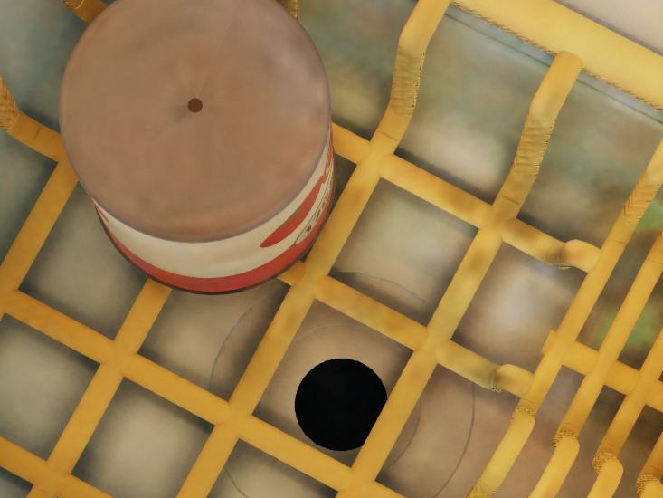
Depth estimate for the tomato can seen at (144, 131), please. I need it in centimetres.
51.4 cm
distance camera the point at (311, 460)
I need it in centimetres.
56.4 cm
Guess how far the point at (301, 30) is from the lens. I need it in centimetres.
51.7 cm
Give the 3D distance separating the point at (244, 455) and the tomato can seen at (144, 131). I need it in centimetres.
8.4 cm
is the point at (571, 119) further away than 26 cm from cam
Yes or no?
Yes
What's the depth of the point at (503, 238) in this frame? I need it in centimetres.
57.1 cm
